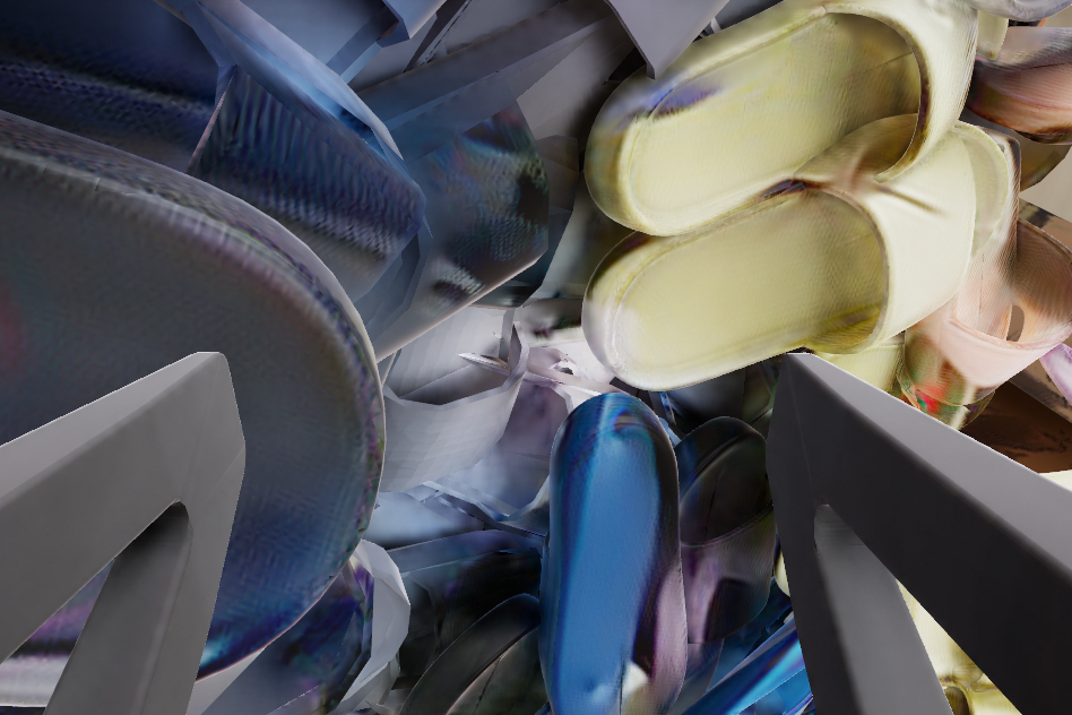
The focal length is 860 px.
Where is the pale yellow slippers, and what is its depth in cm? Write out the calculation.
Position in the image: (766, 128)
Opposite edges: (585, 290), (963, 106)
Apparent size = √((963 − 585)² + (290 − 106)²) = 420 px
True size ≈ 19.6 cm
Distance = focal length × true size ÷ apparent size = 860 × 19.6 ÷ 420 = 40.1 cm
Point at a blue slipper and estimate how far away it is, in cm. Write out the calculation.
Position in the image: (616, 488)
Opposite edges: (541, 569), (681, 569)
Apparent size = 681 − 541 = 140 px
True size ≈ 7.4 cm
Distance = focal length × true size ÷ apparent size = 860 × 7.4 ÷ 140 = 45.5 cm
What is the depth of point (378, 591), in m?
0.396
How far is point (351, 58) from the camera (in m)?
0.260
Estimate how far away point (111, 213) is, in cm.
12.3
